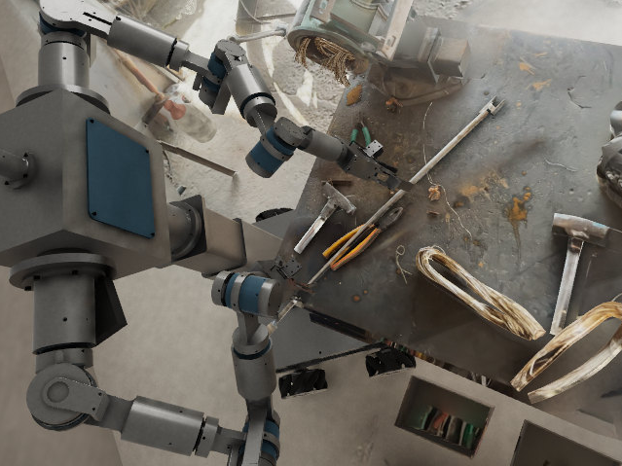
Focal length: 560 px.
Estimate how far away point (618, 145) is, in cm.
108.7
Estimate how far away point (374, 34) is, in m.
1.250
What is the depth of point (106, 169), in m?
1.025
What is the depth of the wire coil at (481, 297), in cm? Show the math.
Physical size ≈ 29.9 cm
Endpoints: (417, 254), (539, 337)
Apparent size = √((539 − 417)² + (337 − 254)²) = 148 px
Depth = focal length × physical size ÷ apparent size = 560 × 29.9 ÷ 148 = 113.1 cm
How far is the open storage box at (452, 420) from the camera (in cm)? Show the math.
Physical size ≈ 20.4 cm
Endpoints: (403, 400), (484, 433)
Apparent size = √((484 − 403)² + (433 − 400)²) = 87 px
Depth = focal length × physical size ÷ apparent size = 560 × 20.4 ÷ 87 = 131.3 cm
